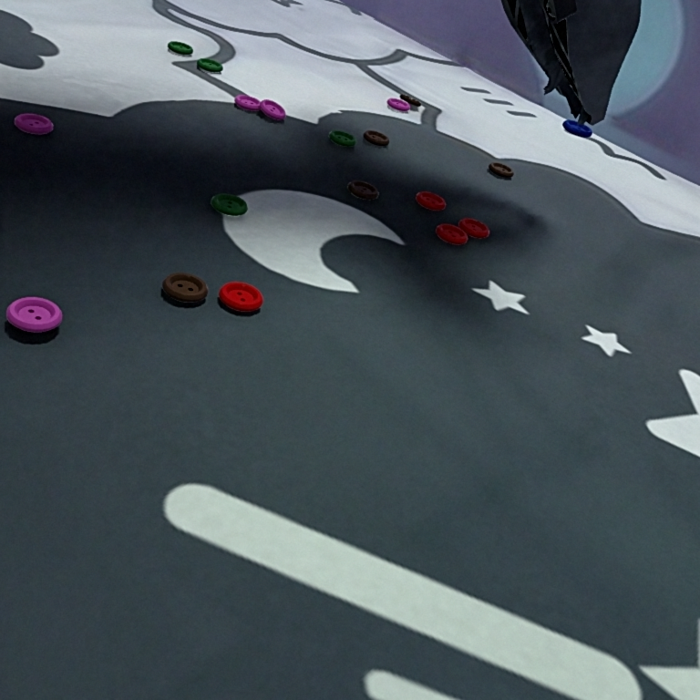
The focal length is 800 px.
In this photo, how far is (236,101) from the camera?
31.9 centimetres

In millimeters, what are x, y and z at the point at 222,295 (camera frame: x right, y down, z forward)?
(-32, -14, 202)

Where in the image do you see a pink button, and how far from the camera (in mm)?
[45, 312], 178 mm

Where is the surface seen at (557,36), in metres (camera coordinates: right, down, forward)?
(0.065, -0.098, 0.252)

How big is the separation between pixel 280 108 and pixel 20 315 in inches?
7.08

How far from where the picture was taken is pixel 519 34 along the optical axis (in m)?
0.281

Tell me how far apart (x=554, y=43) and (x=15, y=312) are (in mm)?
185

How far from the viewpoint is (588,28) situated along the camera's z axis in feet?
0.795

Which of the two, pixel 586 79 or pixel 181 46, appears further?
pixel 181 46

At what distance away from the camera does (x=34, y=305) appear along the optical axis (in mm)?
178

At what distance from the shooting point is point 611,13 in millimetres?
241

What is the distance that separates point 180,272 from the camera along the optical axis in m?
0.204

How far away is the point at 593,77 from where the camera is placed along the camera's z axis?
0.860 ft

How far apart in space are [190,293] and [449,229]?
0.111 m

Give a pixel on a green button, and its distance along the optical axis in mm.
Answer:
[221, 200], 247 mm

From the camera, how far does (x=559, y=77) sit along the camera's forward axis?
0.283m

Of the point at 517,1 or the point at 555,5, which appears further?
the point at 517,1

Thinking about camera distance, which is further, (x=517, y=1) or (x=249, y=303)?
(x=517, y=1)
